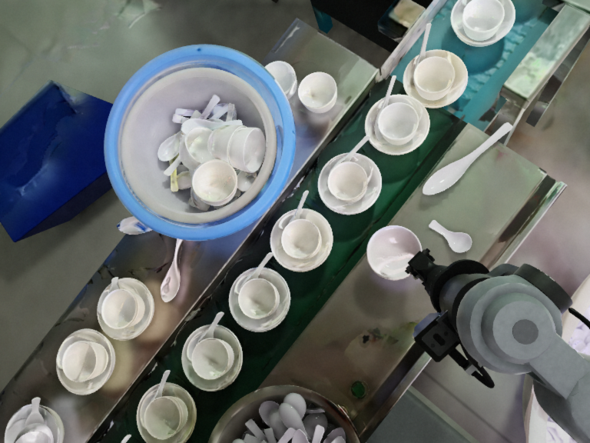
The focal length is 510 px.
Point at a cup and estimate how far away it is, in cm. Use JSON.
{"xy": [430, 86], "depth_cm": 94.9}
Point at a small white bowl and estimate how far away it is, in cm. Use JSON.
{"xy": [387, 253], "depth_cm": 84.5}
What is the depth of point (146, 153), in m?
0.952
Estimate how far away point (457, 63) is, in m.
0.924
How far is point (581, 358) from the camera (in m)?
0.453
